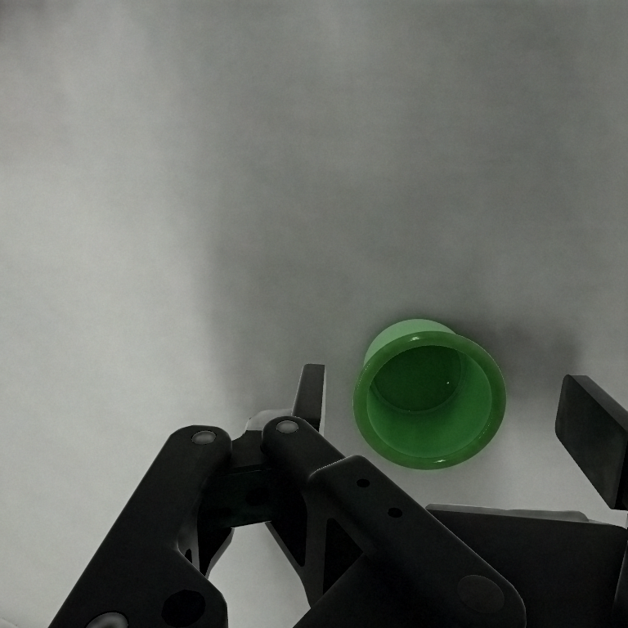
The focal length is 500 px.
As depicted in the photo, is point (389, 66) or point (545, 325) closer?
point (389, 66)

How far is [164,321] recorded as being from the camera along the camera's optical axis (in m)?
0.216

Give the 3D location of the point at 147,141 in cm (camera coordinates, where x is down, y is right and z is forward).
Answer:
(-6.8, -6.5, 19.6)

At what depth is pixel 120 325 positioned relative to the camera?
21.8 centimetres

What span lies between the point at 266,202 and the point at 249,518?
12.6cm

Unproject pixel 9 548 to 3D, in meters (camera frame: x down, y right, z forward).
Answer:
(0.119, -0.155, 0.255)

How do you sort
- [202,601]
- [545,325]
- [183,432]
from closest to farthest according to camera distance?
[202,601] < [183,432] < [545,325]

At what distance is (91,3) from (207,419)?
0.560ft

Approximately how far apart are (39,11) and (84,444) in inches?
7.09

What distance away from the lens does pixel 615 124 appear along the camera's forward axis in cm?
18.6

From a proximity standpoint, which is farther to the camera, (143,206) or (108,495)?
(108,495)

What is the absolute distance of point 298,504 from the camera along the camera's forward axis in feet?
0.383

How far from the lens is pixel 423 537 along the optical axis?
7.6 cm

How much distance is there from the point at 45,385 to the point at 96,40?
146 millimetres

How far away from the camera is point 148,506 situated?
0.089m

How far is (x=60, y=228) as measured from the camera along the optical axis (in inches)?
8.16

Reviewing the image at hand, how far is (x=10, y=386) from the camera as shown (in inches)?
9.01

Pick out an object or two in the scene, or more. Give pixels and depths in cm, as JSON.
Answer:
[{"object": "small green container", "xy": [452, 421], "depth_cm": 20.4}]
